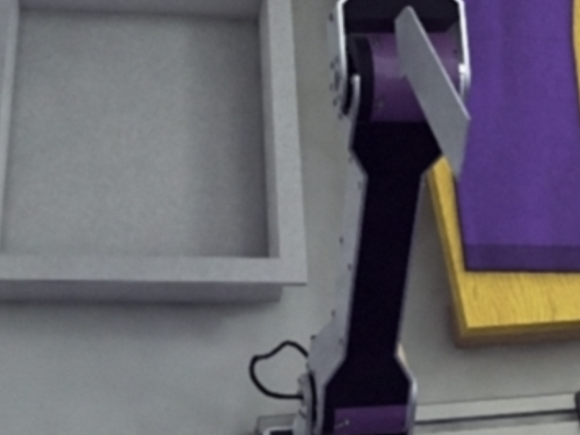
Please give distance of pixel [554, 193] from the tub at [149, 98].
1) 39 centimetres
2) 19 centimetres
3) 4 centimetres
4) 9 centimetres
1) 39 centimetres

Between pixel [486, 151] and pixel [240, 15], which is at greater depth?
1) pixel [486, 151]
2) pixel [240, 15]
2) pixel [240, 15]

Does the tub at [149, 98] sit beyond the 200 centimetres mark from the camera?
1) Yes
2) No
2) No

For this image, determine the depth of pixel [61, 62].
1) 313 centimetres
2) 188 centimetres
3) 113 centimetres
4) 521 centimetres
3) 113 centimetres

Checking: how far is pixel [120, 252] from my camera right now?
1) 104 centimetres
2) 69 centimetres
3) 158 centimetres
1) 104 centimetres

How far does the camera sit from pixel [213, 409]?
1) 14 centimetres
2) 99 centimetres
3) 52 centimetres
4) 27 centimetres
2) 99 centimetres

